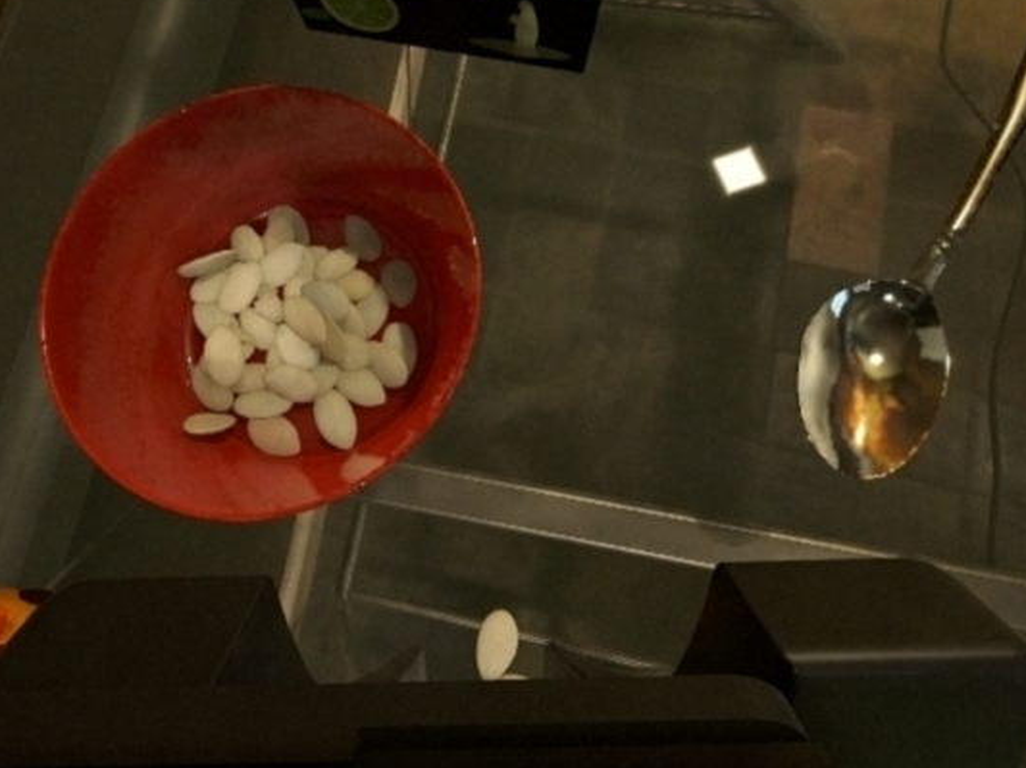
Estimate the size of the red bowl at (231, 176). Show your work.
Real span ≈ 12.0 cm
Opposite edges: (69, 430), (450, 176)
Span in the image = √((450 − 69)² + (430 − 176)²) = 458 px
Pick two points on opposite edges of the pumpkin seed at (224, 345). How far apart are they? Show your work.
Real span ≈ 2.1 cm
Opposite edges: (224, 323), (224, 386)
Span in the image = 386 − 323 = 63 px
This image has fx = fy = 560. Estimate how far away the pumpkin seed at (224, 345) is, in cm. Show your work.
Depth = focal length × real span ÷ span in the image = 560 × 2.1 ÷ 63 = 18.7 cm
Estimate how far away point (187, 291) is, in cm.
19.6
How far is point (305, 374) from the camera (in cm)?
18.2
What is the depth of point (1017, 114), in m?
0.187
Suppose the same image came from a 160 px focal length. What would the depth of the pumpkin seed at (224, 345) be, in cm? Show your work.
Depth = focal length × real span ÷ span in the image = 160 × 2.1 ÷ 63 = 5.3 cm
